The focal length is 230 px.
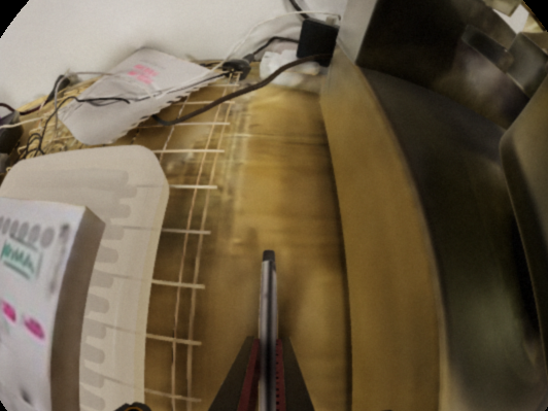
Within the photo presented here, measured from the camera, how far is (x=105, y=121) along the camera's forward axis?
178 mm

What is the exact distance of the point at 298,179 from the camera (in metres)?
0.194

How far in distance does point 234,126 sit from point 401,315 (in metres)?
0.215

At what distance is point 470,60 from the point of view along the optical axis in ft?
0.345

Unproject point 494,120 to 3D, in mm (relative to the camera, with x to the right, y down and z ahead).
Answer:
(229, -95, 146)

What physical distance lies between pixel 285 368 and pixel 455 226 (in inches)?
3.65

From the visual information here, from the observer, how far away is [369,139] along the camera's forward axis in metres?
0.118

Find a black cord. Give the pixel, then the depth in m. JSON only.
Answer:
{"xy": [159, 120], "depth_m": 0.183}

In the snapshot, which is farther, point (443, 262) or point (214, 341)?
point (214, 341)

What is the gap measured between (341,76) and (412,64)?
0.059 metres

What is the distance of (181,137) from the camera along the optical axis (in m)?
0.209

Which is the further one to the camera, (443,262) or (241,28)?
(241,28)

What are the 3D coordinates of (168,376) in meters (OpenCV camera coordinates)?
(-0.070, 0.110, 0.107)

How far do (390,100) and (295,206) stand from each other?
0.106 m

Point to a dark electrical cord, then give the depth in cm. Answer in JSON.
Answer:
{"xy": [247, 58], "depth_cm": 26.5}

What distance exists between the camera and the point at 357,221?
0.130 meters

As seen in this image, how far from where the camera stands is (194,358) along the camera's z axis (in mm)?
117

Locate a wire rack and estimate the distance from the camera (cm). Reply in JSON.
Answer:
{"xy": [187, 231], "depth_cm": 14.0}

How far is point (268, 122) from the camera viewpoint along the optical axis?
0.230 m

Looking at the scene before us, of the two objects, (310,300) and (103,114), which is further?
(103,114)
